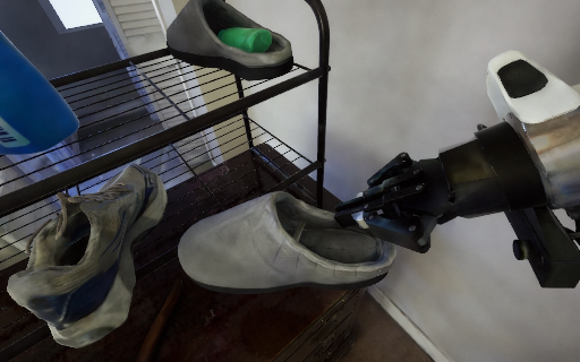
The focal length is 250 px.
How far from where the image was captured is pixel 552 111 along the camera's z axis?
17.7 centimetres

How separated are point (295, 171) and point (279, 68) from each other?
0.369 m

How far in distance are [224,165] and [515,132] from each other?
639 mm

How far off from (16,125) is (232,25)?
309mm

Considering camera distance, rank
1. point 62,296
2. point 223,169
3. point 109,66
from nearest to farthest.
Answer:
point 62,296 → point 109,66 → point 223,169

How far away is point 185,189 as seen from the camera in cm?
66.2

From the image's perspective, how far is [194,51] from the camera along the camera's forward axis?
394 mm

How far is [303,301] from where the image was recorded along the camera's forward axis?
0.441m

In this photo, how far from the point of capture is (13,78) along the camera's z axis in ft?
0.734

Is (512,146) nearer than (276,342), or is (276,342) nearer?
(512,146)

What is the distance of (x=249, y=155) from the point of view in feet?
2.448

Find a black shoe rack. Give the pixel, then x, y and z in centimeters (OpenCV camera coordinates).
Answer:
(152, 143), at (-14.2, -3.9, 25.8)

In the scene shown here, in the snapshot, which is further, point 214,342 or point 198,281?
point 214,342

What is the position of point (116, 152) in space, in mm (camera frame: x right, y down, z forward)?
(-170, -28, 245)

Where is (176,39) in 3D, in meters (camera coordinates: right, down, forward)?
(-0.182, -0.227, 0.402)

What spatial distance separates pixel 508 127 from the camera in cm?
20.1

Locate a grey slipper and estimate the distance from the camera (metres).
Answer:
[239, 261], 0.265 metres

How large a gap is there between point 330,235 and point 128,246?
0.268 meters

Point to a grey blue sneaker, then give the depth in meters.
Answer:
(65,268), 0.246 meters

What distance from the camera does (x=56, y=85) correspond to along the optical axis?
39.9 cm
